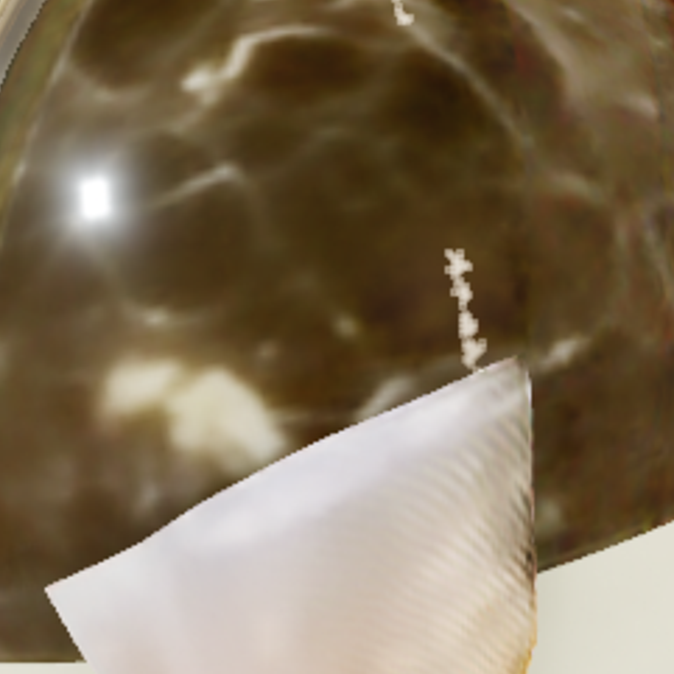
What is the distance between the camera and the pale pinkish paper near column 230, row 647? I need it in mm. 48 mm.
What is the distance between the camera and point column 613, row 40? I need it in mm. 91 mm.
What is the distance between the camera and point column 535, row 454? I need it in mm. 82 mm.
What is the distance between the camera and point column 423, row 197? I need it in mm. 84 mm.
